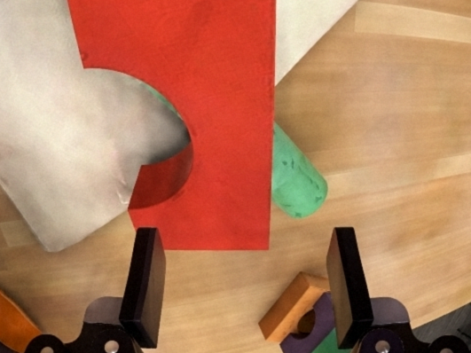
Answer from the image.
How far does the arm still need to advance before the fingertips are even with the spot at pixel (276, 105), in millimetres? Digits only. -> 126
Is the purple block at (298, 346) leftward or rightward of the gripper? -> right
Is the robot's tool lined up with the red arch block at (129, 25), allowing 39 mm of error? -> no
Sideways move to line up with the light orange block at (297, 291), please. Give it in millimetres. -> 45 to the right
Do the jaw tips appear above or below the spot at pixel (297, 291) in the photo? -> above
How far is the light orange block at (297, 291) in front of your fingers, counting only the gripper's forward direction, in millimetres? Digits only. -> 85
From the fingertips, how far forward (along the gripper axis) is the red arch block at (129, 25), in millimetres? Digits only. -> 39
